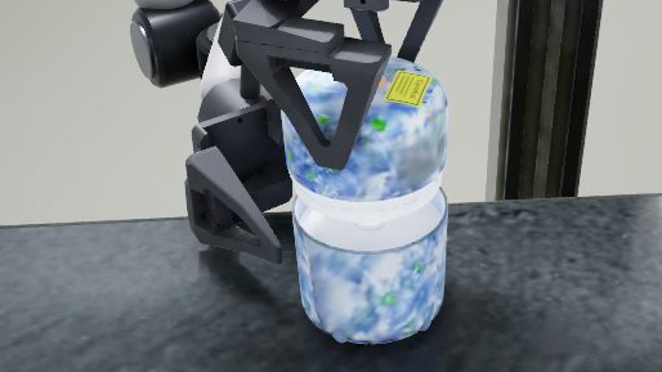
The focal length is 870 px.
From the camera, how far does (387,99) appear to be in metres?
0.430

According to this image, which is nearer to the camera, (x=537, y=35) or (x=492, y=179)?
(x=537, y=35)

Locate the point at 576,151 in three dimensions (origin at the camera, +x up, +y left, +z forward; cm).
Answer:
(4.0, -28.4, 98.6)

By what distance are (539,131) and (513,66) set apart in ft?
0.313

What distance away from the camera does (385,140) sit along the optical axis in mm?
417

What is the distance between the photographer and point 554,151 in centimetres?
100.5

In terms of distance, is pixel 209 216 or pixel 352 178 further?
pixel 209 216

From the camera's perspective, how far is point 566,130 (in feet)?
3.241

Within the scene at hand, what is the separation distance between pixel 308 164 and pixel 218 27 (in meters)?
0.232

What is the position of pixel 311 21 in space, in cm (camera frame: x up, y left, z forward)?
(7.3, 0.9, 38.0)

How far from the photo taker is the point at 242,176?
58.4 centimetres

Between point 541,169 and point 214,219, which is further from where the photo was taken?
point 541,169

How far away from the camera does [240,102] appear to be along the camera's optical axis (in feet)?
1.886

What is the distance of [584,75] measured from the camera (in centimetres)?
92.9

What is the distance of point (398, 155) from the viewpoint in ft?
1.387

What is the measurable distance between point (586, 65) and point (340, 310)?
55.5 cm

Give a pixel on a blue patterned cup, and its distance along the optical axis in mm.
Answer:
(374, 287), 467 mm

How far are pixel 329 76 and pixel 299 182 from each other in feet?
0.188
